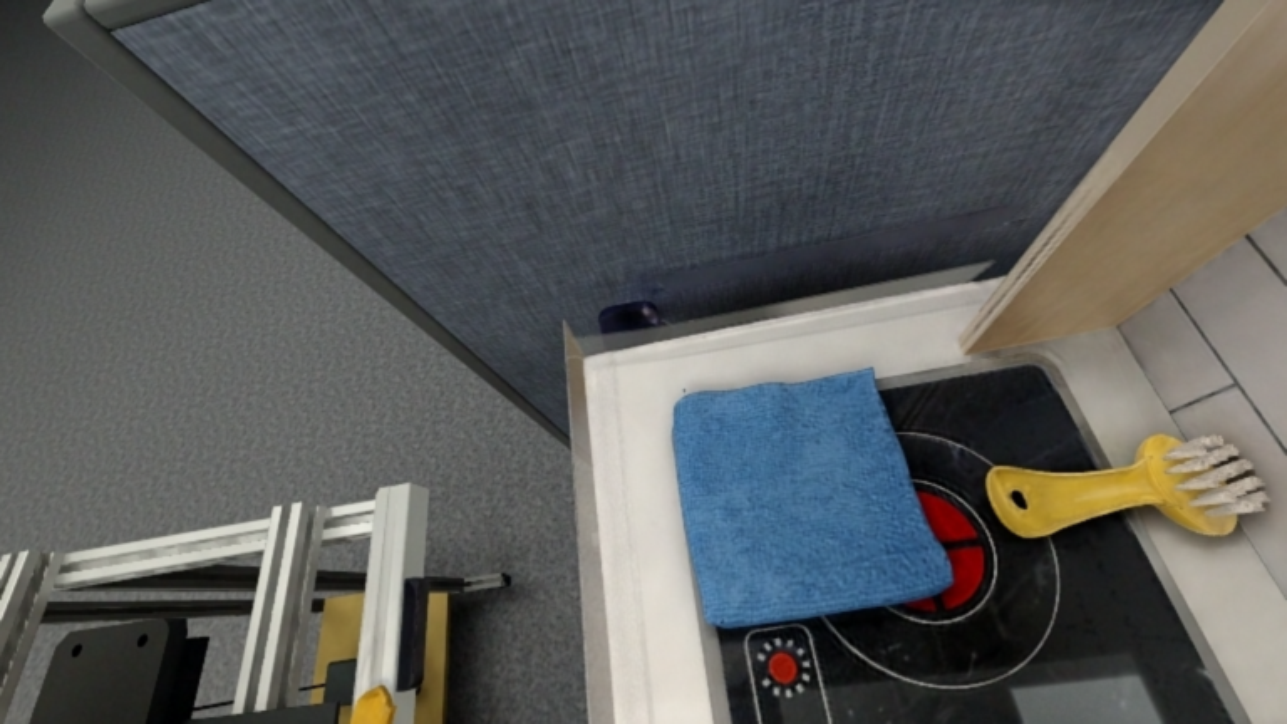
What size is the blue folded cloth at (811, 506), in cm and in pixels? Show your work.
Actual size ≈ 10.7 cm
Edge pixels: (792, 384), (828, 614)
Size in the image = √((828 - 792)² + (614 - 384)²) = 233 px
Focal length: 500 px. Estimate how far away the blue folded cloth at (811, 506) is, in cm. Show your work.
Depth = focal length · actual size / size in the image = 500 · 10.7 / 233 = 23.0 cm
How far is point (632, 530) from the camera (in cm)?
25.6
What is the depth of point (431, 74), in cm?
22.0
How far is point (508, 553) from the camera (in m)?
0.90
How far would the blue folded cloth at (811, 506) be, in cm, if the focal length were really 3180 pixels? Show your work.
Depth = focal length · actual size / size in the image = 3180 · 10.7 / 233 = 146.0 cm
